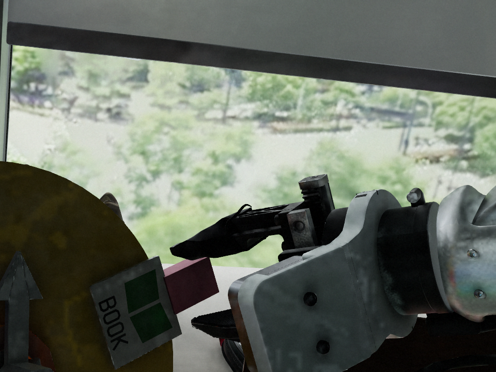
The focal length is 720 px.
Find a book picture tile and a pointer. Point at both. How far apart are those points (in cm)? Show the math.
Book picture tile: at (124, 312), depth ~ 37.8 cm
Pointer: at (17, 313), depth ~ 32.0 cm
Offset in the image plane ~ 4.4 cm
Depth offset = 37.8 - 32.0 = 5.8 cm
Straight-line distance = sqrt(offset in the image plane**2 + depth offset**2) = sqrt(4.4**2 + 5.8**2) = 7.3 cm
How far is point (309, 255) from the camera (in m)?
0.290
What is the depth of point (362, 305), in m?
0.294
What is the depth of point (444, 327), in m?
0.323
